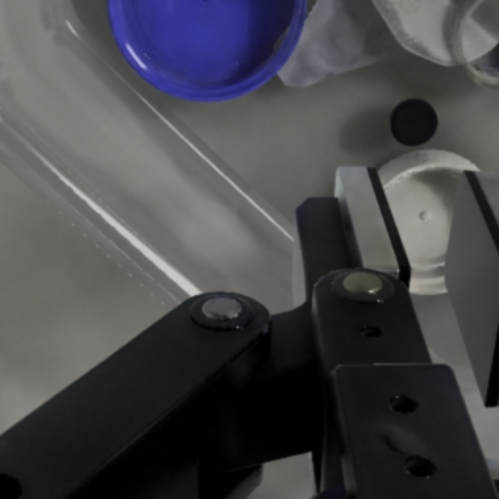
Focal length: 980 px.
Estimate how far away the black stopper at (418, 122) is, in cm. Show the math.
Real size ≈ 1.0 cm
Edges: (388, 122), (438, 122)
Apparent size = 438 - 388 = 50 px
Distance from the camera = focal length · real size / apparent size = 980 · 1.0 / 50 = 19.6 cm
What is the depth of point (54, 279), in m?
0.243
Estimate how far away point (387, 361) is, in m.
0.108
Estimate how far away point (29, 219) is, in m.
0.236
